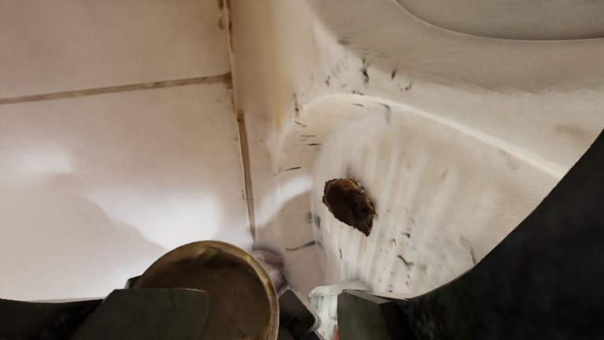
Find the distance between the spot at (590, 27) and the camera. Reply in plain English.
Maybe 145 millimetres.
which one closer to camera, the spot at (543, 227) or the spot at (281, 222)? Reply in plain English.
That would be the spot at (543, 227).
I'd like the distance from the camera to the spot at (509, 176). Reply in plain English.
The depth is 179 millimetres.
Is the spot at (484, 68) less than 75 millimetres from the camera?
Nope
